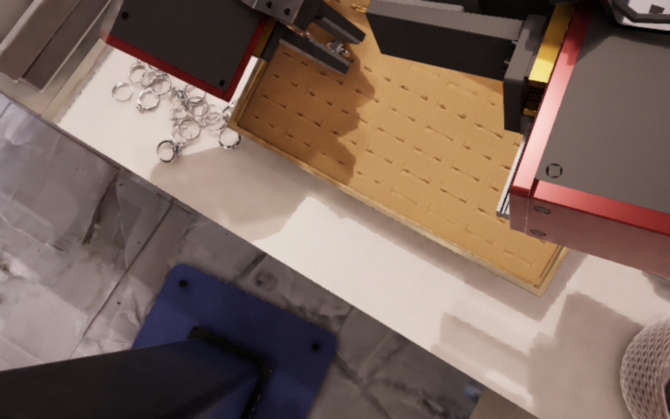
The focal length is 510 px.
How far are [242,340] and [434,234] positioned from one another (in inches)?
32.48

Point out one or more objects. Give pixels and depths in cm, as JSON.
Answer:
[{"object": "gray jewelry tray", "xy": [38, 78], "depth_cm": 45.8}]

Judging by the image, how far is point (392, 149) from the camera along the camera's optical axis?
16.61 inches

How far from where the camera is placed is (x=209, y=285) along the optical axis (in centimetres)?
116.2

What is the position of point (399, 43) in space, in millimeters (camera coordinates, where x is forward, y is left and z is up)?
(212, -27, 69)

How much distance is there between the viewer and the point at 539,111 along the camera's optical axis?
158mm

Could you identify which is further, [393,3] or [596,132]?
[393,3]

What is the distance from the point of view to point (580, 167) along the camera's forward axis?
149 millimetres

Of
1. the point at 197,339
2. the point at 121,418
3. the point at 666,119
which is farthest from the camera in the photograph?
the point at 197,339

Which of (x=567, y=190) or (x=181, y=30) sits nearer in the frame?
(x=567, y=190)

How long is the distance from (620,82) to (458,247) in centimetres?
26.4

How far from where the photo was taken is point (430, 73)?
415mm

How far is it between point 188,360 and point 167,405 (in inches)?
10.44

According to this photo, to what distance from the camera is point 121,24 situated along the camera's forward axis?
0.294 m

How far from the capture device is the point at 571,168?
150mm

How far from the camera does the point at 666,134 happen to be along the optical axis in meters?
0.144

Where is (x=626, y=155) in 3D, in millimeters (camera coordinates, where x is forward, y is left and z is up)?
(146, -84, 15)

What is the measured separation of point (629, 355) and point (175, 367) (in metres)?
0.621
